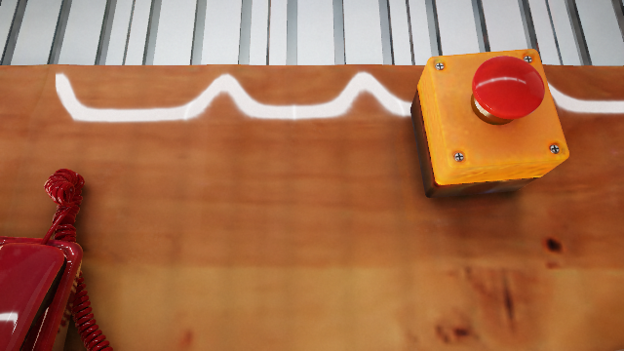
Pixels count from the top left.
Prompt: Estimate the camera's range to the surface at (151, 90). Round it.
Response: 14 inches

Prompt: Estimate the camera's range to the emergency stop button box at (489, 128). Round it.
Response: 10 inches

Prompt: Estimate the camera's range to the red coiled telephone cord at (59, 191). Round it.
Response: 11 inches

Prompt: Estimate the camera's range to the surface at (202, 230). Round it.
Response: 12 inches

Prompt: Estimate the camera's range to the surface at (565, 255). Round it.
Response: 12 inches

